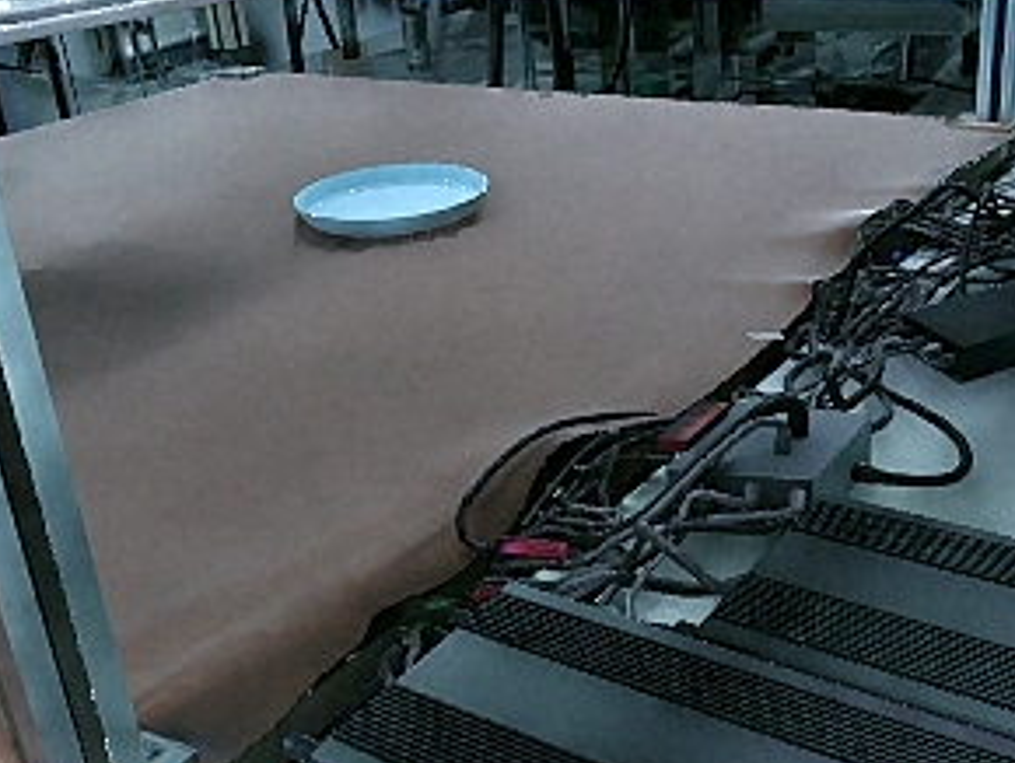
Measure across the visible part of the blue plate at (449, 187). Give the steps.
Actual size ≈ 18.1 cm
Edges: (298, 210), (485, 189)
Size in the image = √((485 - 298)² + (210 - 189)²) = 188 px
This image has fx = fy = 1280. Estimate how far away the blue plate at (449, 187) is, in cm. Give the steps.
Depth = focal length · actual size / size in the image = 1280 · 18.1 / 188 = 123.2 cm
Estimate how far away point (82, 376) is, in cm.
92.1
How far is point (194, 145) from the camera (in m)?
1.56
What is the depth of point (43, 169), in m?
1.50
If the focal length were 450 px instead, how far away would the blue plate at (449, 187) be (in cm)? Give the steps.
Depth = focal length · actual size / size in the image = 450 · 18.1 / 188 = 43.3 cm
